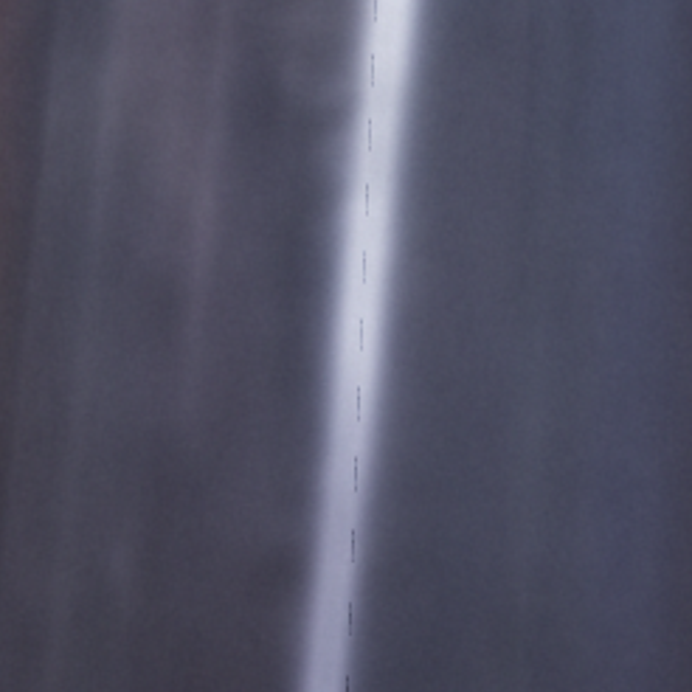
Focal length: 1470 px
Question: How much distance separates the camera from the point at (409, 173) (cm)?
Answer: 6.3 centimeters

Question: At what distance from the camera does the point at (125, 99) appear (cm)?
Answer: 6.7 centimeters

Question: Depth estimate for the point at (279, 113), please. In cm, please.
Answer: 6.4 centimeters

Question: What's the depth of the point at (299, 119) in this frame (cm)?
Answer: 6.4 centimeters

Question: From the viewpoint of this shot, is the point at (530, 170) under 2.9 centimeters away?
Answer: no

